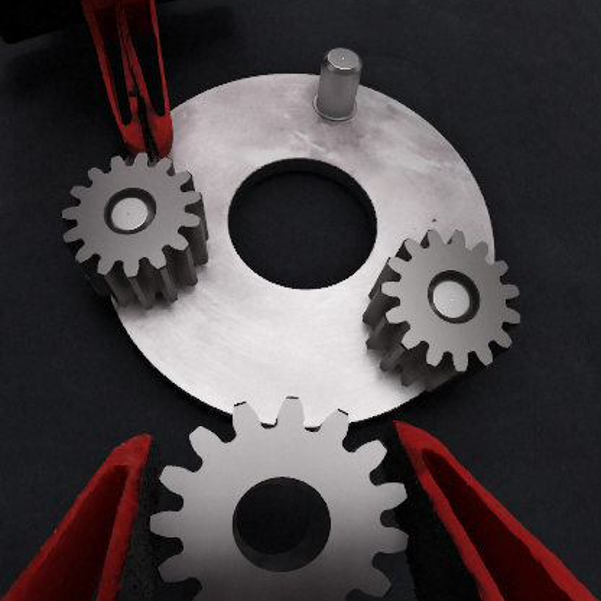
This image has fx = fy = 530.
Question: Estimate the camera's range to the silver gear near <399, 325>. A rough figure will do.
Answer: approximately 6in

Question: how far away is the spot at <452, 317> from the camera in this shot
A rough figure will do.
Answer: approximately 6in

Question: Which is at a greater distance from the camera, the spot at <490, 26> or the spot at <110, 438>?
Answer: the spot at <490, 26>

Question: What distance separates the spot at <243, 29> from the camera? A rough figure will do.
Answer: approximately 9in

